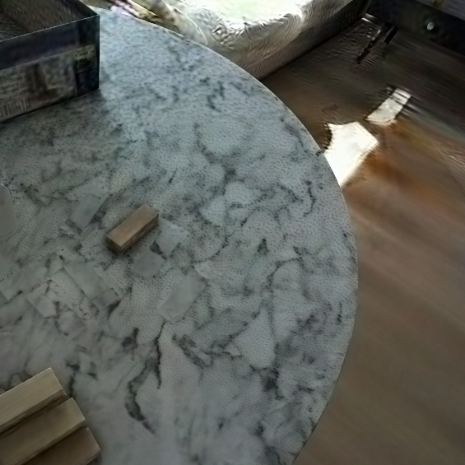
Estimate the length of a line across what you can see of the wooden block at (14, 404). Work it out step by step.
Real span ~ 2.8 cm
Endpoints: (7, 391), (23, 418)
Span in pixels = sqrt((23 - 7)**2 + (418 - 391)**2) = 31 px
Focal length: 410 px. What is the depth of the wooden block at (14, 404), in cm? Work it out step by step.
Distance from the camera = focal length * real span / span in pixels = 410 * 2.8 / 31 = 37.0 cm
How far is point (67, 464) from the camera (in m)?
0.363
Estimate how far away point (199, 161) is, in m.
0.637
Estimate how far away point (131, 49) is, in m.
0.792
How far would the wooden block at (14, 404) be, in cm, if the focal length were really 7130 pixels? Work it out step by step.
Distance from the camera = focal length * real span / span in pixels = 7130 * 2.8 / 31 = 644.0 cm
